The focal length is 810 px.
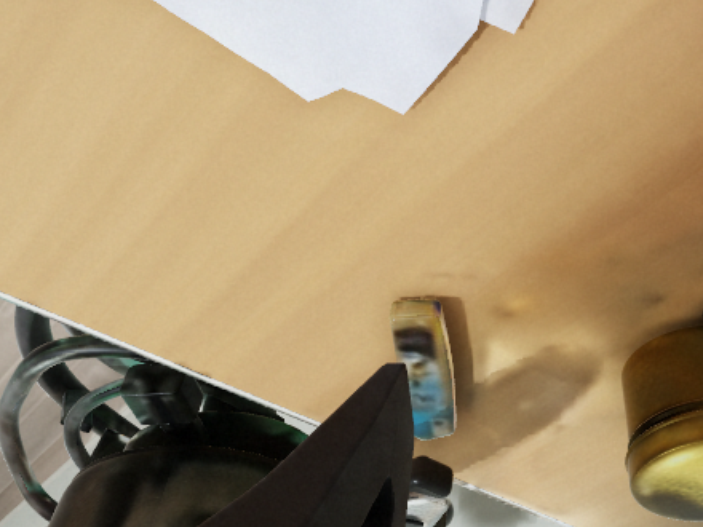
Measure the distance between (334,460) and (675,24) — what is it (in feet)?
0.578

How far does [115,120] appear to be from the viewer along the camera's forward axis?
269 millimetres

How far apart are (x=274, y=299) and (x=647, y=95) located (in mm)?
166

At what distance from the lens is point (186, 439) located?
513 millimetres

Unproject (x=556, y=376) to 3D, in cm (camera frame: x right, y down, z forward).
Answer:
(9.0, 4.8, 34.7)

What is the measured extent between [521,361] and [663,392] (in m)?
0.063

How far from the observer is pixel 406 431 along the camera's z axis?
11.5 cm

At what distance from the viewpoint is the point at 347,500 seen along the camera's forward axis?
3.46 inches

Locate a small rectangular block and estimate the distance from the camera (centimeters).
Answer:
(428,371), 33.6 centimeters

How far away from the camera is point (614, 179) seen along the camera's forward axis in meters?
0.258

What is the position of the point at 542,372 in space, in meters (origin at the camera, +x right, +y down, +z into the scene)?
(0.084, 0.046, 0.347)

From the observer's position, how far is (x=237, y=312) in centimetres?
33.8

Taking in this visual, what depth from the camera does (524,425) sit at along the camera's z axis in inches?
14.95

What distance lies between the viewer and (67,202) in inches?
11.87
